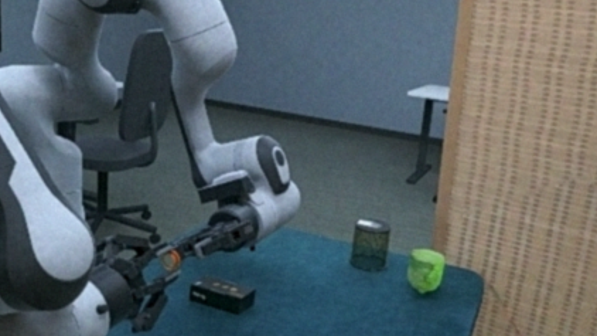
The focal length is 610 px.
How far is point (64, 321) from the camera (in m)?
0.641
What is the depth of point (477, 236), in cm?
142.7
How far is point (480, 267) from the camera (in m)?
1.434
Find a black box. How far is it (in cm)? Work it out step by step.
Position in the image: (244, 295)
Endpoints: (190, 286), (253, 303)
Span in pixels = √((253 − 190)² + (303 − 286)²) = 65 px
True span ≈ 12.2 cm
Depth = focal length × true span / span in pixels = 610 × 12.2 / 65 = 114.5 cm
